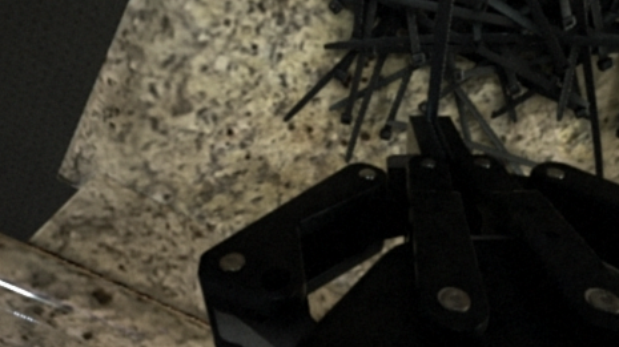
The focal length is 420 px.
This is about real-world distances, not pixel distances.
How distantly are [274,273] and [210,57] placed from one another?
0.20 metres

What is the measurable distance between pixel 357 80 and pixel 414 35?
0.140ft

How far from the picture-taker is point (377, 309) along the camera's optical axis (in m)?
0.08

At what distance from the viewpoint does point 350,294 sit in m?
0.09

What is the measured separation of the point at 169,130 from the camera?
0.29 meters

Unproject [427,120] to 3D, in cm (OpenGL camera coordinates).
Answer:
(4.5, 2.0, -15.6)

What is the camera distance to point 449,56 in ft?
0.80

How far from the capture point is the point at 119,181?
1.034 feet

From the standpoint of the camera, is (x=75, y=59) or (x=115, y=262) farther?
(x=75, y=59)

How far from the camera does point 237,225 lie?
32.8cm

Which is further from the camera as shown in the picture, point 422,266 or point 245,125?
point 245,125

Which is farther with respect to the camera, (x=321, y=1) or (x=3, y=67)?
(x=3, y=67)

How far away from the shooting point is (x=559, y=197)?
11.0 centimetres

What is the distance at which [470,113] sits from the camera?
0.874 ft

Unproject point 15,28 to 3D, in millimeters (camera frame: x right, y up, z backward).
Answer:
(-766, 380, -1142)

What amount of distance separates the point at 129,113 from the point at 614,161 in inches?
12.91

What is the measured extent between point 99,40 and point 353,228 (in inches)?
48.20
